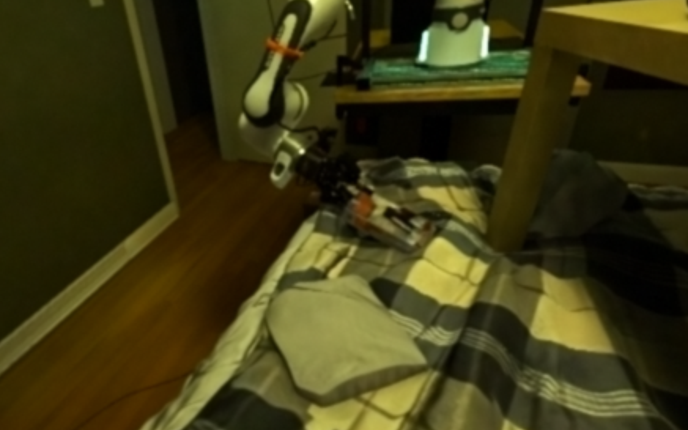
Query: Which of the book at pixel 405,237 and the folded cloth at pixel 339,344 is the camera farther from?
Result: the book
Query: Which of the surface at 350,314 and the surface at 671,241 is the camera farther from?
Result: the surface at 671,241
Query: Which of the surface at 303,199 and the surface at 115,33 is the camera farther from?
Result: the surface at 303,199
